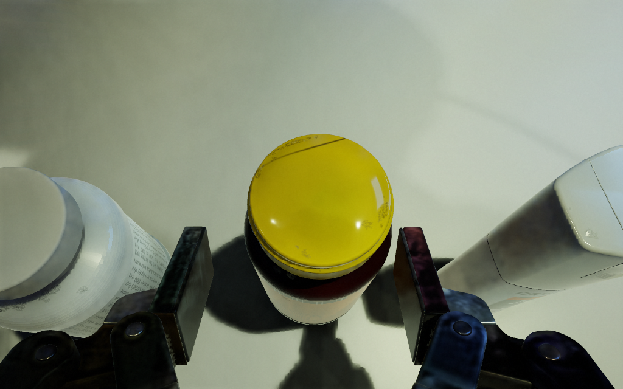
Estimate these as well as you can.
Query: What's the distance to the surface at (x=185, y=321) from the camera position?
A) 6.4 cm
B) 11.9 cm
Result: B
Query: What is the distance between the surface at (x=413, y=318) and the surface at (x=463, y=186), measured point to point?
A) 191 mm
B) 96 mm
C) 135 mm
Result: C
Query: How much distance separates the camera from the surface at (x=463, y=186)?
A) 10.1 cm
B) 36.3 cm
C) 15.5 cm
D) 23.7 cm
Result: D
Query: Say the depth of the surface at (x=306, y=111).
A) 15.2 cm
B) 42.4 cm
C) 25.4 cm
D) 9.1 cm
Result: C
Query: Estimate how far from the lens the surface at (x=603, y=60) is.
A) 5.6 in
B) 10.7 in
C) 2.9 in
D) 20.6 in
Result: B
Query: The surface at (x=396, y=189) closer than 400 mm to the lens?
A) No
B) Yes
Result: B
